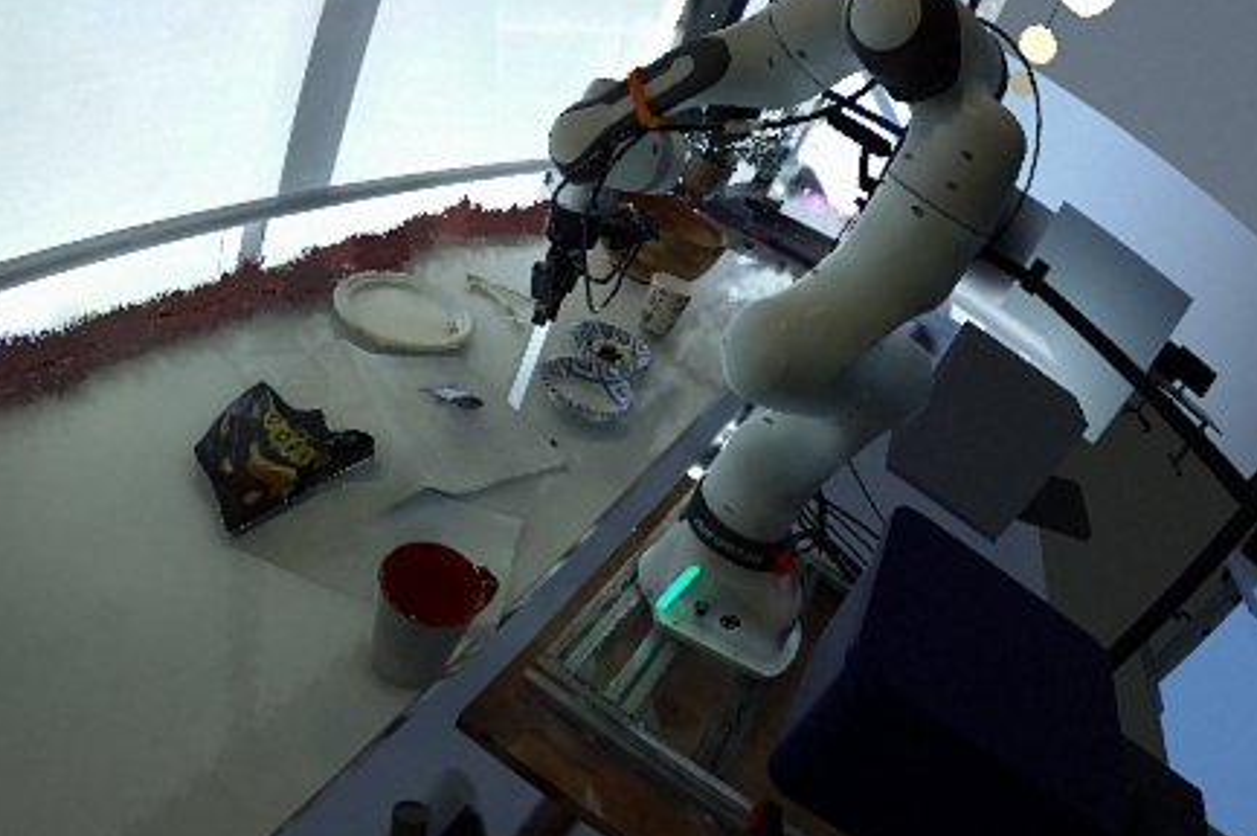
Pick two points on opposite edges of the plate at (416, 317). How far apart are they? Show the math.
Physical span ≈ 22.3 cm
Edge pixels: (334, 290), (475, 331)
Apparent span = √((475 − 334)² + (331 − 290)²) = 147 px
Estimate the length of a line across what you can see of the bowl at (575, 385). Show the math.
Physical span ≈ 14.3 cm
Edge pixels: (540, 368), (629, 412)
Apparent span = √((629 − 540)² + (412 − 368)²) = 99 px
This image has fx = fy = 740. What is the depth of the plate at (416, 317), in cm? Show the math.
Distance from the camera = focal length × physical span ÷ apparent span = 740 × 22.3 ÷ 147 = 112.3 cm
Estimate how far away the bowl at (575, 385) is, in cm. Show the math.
Distance from the camera = focal length × physical span ÷ apparent span = 740 × 14.3 ÷ 99 = 106.9 cm
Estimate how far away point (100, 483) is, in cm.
63.5
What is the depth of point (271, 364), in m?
0.885
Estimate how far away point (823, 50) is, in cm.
62.1
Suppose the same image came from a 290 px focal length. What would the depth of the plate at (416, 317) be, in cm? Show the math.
Distance from the camera = focal length × physical span ÷ apparent span = 290 × 22.3 ÷ 147 = 44.0 cm
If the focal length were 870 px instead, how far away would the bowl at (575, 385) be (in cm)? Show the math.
Distance from the camera = focal length × physical span ÷ apparent span = 870 × 14.3 ÷ 99 = 125.7 cm
